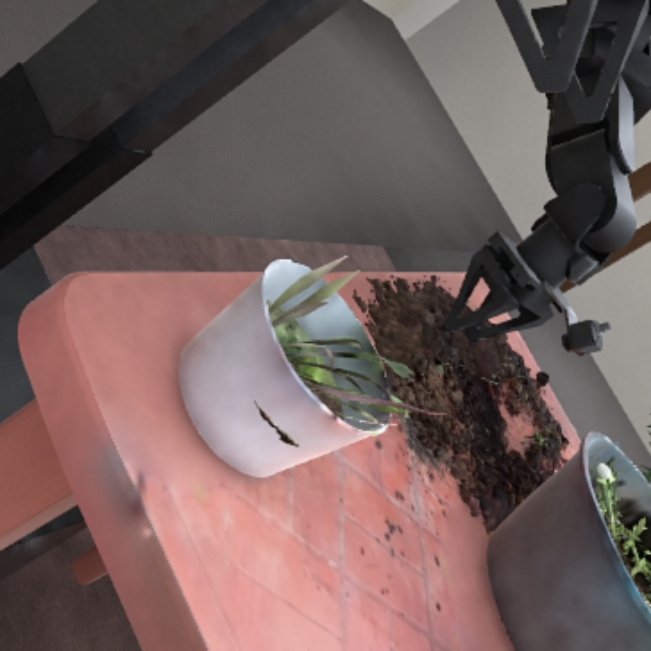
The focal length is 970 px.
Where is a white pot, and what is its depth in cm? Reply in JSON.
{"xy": [251, 362], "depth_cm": 53.4}
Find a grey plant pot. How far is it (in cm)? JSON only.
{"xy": [596, 641], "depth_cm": 69.7}
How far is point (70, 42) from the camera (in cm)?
84.5
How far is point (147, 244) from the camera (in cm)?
204.5
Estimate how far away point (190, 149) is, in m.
2.46
